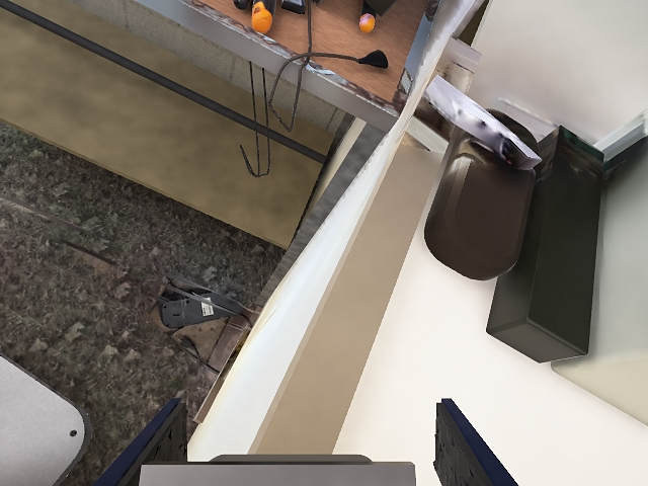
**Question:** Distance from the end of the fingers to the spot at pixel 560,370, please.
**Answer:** ~341 millimetres

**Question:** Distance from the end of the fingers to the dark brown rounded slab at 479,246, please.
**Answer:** ~282 millimetres

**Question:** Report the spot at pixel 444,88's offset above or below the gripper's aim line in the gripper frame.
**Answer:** 204 millimetres up

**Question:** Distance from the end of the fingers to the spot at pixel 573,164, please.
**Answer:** ~446 millimetres

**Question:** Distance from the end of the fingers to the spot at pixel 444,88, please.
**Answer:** ~379 millimetres

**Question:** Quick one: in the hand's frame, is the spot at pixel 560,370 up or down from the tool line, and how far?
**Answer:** 74 millimetres down

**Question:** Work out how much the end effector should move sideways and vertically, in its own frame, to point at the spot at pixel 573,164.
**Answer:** 283 millimetres right and 130 millimetres up

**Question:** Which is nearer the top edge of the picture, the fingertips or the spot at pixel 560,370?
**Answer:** the spot at pixel 560,370

